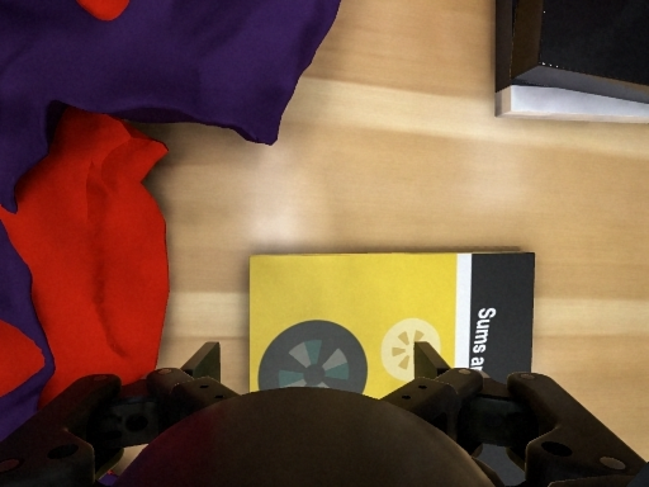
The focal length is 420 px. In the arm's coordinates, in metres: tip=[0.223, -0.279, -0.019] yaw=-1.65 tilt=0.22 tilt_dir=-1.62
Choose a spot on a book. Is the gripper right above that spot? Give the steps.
Book: at (525, 95)
Spot straight below the gripper: (300, 329)
Offset right in the image ≈ 0.142 m
Offset up in the image ≈ 0.144 m
Image right, in the arm's axes = (cos(yaw), sin(yaw)) = (cos(-1.65), sin(-1.65)) = (-0.079, -0.997)
Image up, in the arm's axes = (-sin(yaw), cos(yaw)) = (0.997, -0.079)
Move = offset right × image right + offset up × image up = 0.142 × (-0.079, -0.997) + 0.144 × (0.997, -0.079) = (0.132, -0.153) m
New position = tip + move = (0.223, -0.279) + (0.132, -0.153) = (0.355, -0.432) m
Distance to move = √(0.132² + (-0.153)²) = 0.202 m
Lined up (within 0.02 m)? 0.202 ≥ 0.02, so no
